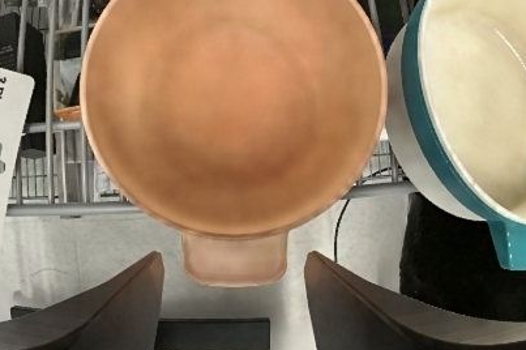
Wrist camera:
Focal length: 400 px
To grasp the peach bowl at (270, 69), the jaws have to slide right.
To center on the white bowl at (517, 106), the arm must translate right.
